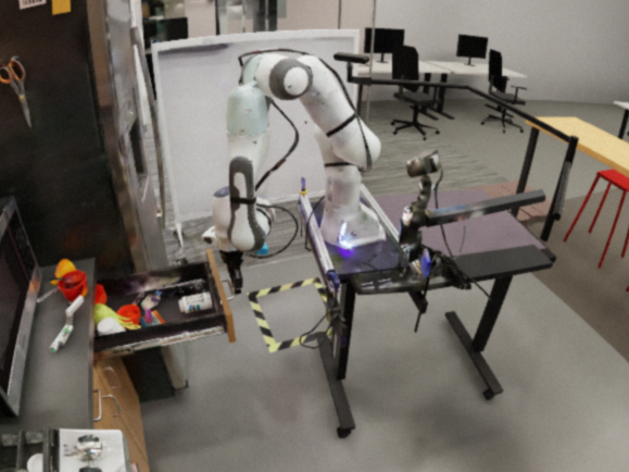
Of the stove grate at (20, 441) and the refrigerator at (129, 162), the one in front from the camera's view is the stove grate.
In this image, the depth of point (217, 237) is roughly 117.9 cm.
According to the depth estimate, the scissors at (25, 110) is 93.0 cm from the camera.
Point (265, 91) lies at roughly 96.4 cm from the camera.
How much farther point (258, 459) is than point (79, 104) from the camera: 54.7 cm.
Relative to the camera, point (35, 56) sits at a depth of 87.8 cm.
